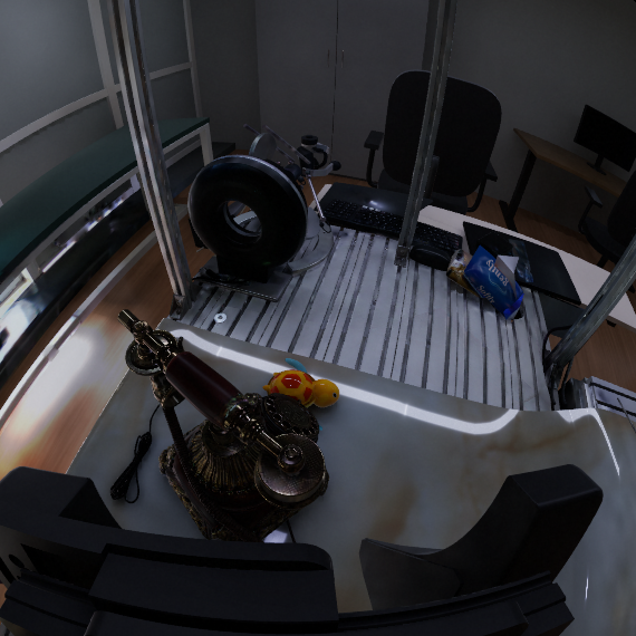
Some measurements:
Out of the bundled black cable seen at column 127, row 474 and the keyboard seen at column 378, row 221, closest to the camera is the bundled black cable.
Measured from the camera, pixel column 154, row 488 is 412 millimetres away.
Pixel column 160, row 407 sits 502 millimetres from the camera.
